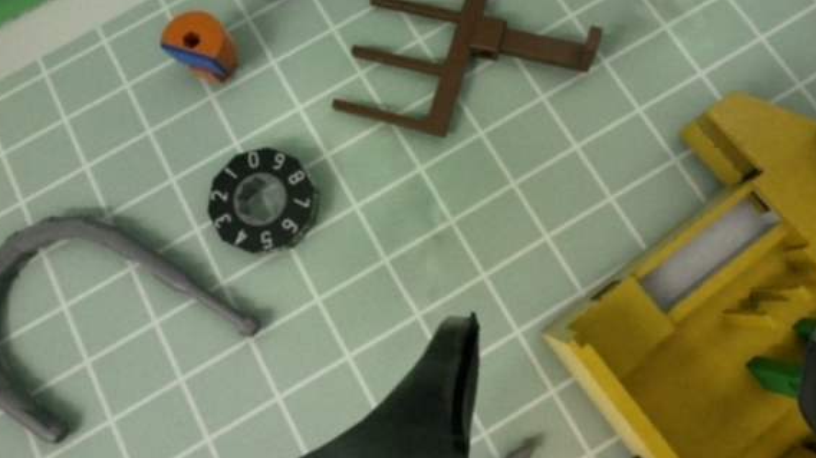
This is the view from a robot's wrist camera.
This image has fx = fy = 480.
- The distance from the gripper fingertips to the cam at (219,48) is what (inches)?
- 11.3 inches
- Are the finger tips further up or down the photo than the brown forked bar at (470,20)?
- Down
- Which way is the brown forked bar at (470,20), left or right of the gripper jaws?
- Left
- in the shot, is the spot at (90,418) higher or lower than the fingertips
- Lower
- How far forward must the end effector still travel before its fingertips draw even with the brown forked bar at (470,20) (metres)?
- 0.240 metres
